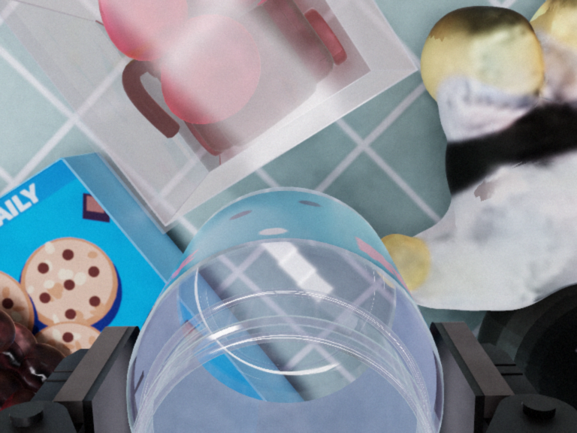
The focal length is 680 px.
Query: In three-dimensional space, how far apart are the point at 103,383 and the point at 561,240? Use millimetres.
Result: 169mm
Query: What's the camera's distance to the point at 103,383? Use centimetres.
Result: 12.1cm
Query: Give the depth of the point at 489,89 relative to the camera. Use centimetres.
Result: 24.5cm
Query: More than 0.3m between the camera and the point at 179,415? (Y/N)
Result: N
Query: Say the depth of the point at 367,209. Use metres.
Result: 0.297m
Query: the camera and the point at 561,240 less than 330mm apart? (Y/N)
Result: Y
